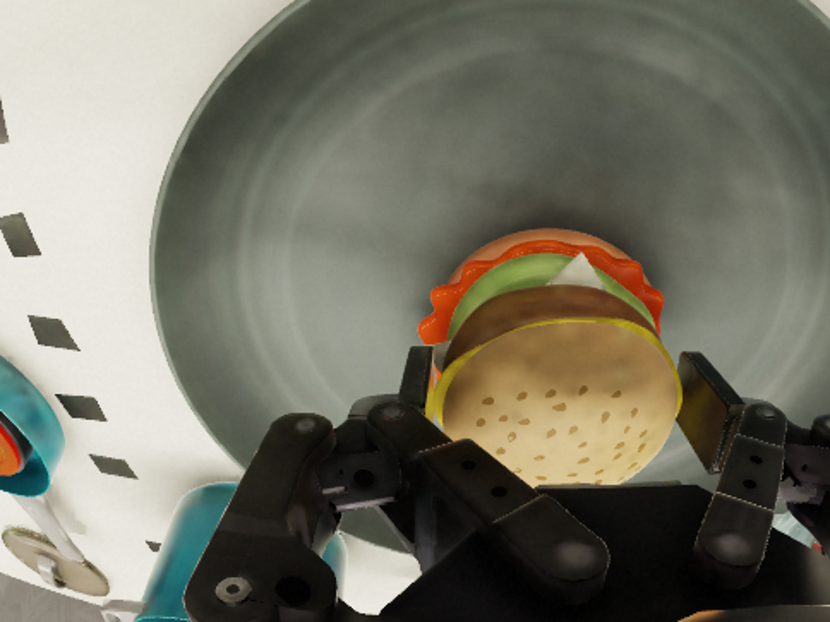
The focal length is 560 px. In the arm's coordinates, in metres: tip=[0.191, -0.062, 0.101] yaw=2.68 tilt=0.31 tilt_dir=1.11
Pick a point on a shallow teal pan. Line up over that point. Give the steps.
Shallow teal pan: at (30, 403)
Spot straight below the gripper: (552, 353)
Offset right in the picture ≈ -0.244 m
Offset up in the picture ≈ -0.046 m
Picture right, in the arm's axes = (cos(yaw), sin(yaw)) = (cos(2.68), sin(2.68)) = (-0.895, 0.445)
Picture up, in the arm's axes = (-sin(yaw), cos(yaw)) = (-0.445, -0.895)
Move = offset right × picture right + offset up × picture up = -0.244 × (-0.895, 0.445) + (-0.046) × (-0.445, -0.895) = (0.239, -0.067) m
New position = tip + move = (0.191, -0.062) + (0.239, -0.067) = (0.430, -0.129) m
Length of the move = √(0.239² + (-0.067)²) = 0.248 m
Already lined up (within 0.02 m)? 0.248 ≥ 0.02, so no
